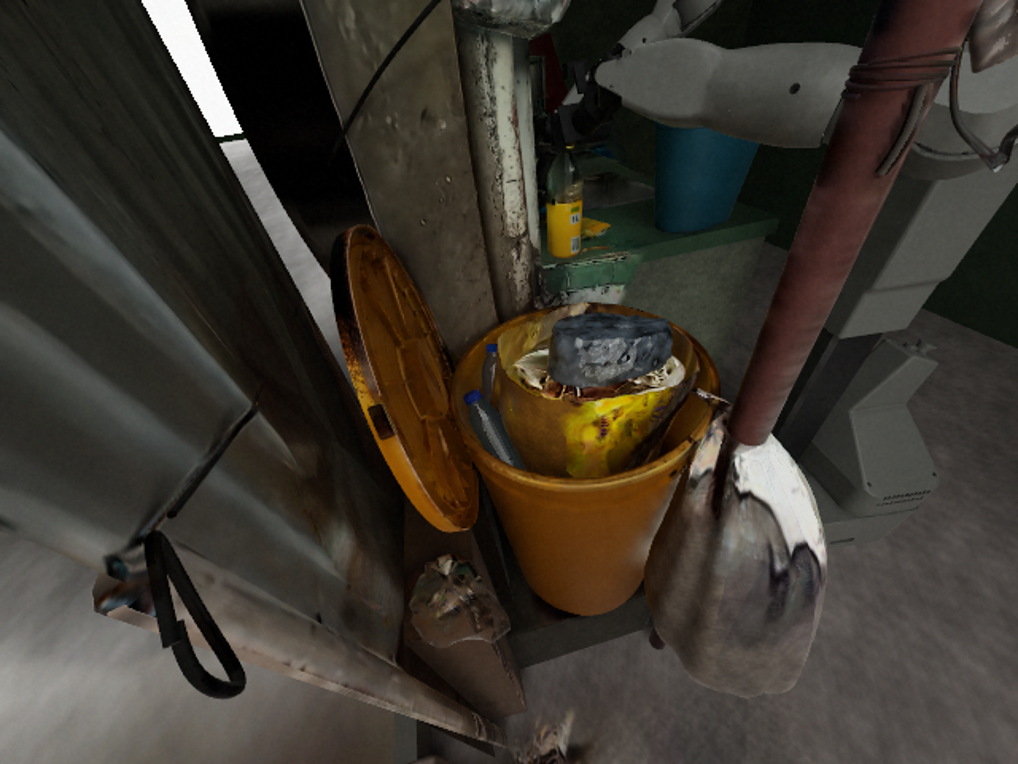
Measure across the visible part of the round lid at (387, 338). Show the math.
Real size ≈ 39.6 cm
Edge pixels: (346, 229), (459, 531)
Size in pixels = √((459 − 346)² + (531 − 229)²) = 322 px
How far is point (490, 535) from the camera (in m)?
0.68
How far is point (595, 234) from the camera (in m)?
0.98
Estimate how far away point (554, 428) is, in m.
0.51
